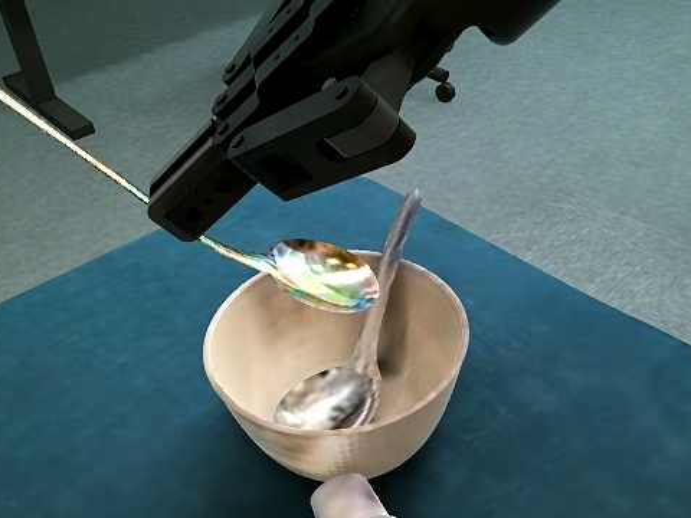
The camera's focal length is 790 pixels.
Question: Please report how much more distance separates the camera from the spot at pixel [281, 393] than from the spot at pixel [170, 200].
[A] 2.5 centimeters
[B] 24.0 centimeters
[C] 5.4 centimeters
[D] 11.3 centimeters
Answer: [D]

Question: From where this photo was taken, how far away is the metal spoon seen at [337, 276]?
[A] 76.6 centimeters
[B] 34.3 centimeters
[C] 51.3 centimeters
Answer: [B]

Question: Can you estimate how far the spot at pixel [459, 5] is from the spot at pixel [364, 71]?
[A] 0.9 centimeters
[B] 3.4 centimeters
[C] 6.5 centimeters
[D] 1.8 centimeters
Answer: [B]

